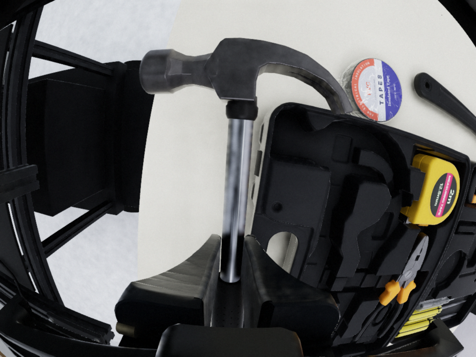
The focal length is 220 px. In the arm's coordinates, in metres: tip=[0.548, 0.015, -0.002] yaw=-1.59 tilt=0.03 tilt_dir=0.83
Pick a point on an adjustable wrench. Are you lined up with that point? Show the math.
Adjustable wrench: at (427, 87)
Going straight down, the gripper lands at: (235, 209)
Offset right in the image ≈ 0.169 m
Offset up in the image ≈ 0.127 m
Image right, in the arm's axes = (cos(yaw), sin(yaw)) = (cos(-1.59), sin(-1.59)) = (-0.019, -1.000)
Image up, in the arm's axes = (-sin(yaw), cos(yaw)) = (1.000, -0.019)
Move = offset right × image right + offset up × image up = 0.169 × (-0.019, -1.000) + 0.127 × (1.000, -0.019) = (0.124, -0.171) m
New position = tip + move = (0.548, 0.015) + (0.124, -0.171) = (0.672, -0.156) m
Length of the move = √(0.124² + (-0.171)²) = 0.211 m
Lined up (within 0.02 m)? 0.211 ≥ 0.02, so no
